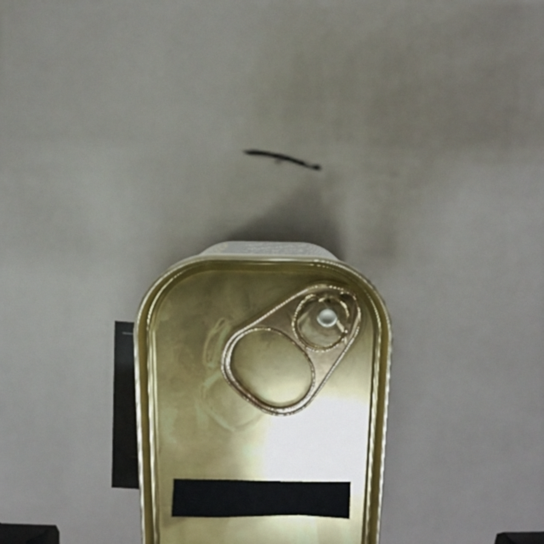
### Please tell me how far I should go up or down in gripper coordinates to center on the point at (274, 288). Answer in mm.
up 49 millimeters

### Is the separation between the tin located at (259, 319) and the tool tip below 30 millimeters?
no

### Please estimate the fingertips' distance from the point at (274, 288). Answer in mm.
52 millimeters

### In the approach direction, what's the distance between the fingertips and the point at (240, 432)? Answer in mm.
23 millimeters

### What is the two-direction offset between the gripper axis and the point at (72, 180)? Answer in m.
left 0.063 meters, then up 0.082 meters

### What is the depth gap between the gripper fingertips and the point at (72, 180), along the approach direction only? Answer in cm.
5.9 centimeters

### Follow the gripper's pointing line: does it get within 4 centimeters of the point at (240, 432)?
yes

